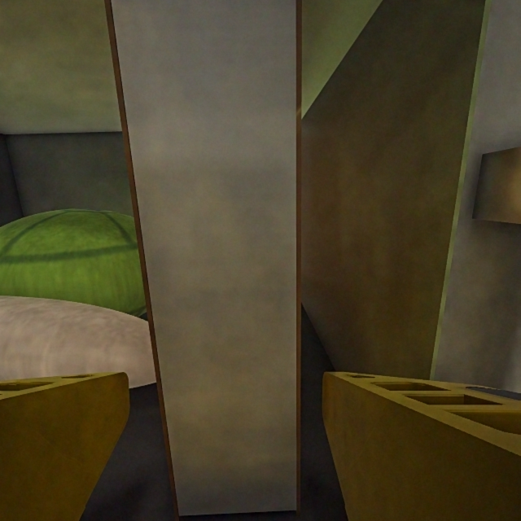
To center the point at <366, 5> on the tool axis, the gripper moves 5.6 centimeters to the right and 14.5 centimeters up.
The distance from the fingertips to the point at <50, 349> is 9.6 centimeters.
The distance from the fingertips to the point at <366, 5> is 16.4 centimeters.
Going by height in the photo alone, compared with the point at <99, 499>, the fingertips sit higher.
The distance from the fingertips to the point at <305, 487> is 5.6 centimeters.
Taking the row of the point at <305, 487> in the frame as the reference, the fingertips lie above it.
